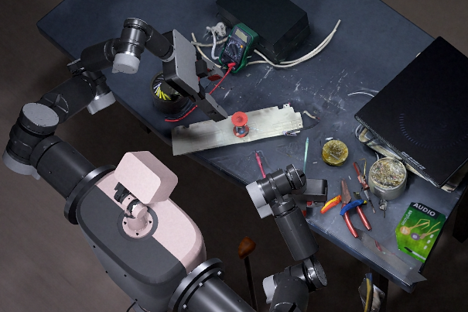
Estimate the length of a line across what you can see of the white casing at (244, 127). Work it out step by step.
Real span: about 39.7 cm
Edges: (171, 140), (314, 116)
Span in the image = sqrt((314 - 171)^2 + (140 - 116)^2) = 145 px
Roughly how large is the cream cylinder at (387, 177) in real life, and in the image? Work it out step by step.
Real span: about 11.4 cm
Edges: (387, 157), (387, 199)
Span in the image = 199 - 157 = 42 px
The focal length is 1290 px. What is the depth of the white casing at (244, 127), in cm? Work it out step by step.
Distance from the camera = focal length * real span / span in the image = 1290 * 39.7 / 145 = 353.2 cm
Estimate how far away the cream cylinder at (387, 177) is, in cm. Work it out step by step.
Distance from the camera = focal length * real span / span in the image = 1290 * 11.4 / 42 = 350.1 cm
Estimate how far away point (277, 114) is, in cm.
355.9
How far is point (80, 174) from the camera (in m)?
2.977
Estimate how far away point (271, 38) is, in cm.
353.8
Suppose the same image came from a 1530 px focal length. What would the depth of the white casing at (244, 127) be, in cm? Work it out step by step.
Distance from the camera = focal length * real span / span in the image = 1530 * 39.7 / 145 = 418.9 cm
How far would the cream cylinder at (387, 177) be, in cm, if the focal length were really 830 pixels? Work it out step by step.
Distance from the camera = focal length * real span / span in the image = 830 * 11.4 / 42 = 225.3 cm
